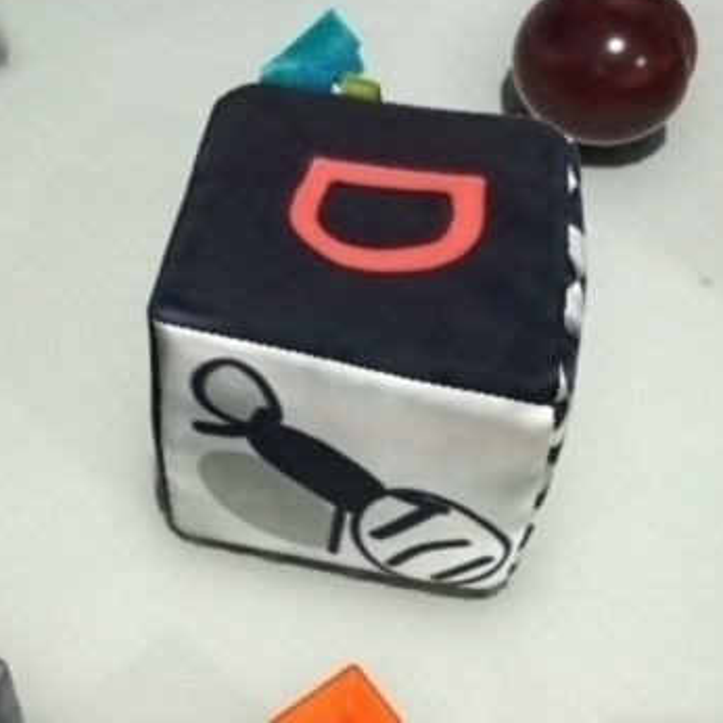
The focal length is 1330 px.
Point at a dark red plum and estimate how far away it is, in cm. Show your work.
Pixel: (604, 34)
Edges: (512, 58), (697, 58)
Apparent span = 697 − 512 = 185 px
Real span ≈ 5.2 cm
Distance from the camera = focal length × real span ÷ apparent span = 1330 × 5.2 ÷ 185 = 37.4 cm
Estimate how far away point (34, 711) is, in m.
0.284
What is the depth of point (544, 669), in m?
0.292
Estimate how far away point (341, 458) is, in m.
0.266
